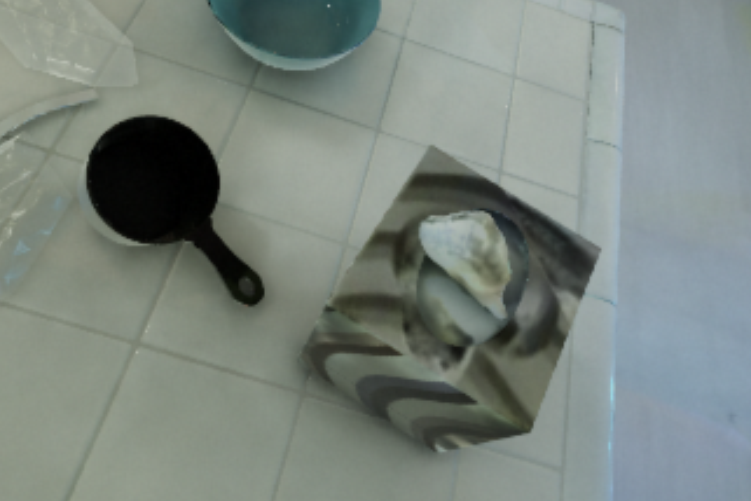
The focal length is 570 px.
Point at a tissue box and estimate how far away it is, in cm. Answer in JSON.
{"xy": [410, 364], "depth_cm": 26.9}
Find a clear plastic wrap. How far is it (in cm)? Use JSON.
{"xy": [50, 38], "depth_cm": 44.2}
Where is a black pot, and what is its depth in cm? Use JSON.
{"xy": [136, 160], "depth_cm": 38.8}
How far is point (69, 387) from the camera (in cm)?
34.4
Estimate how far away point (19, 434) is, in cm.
32.8
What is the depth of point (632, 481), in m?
1.329
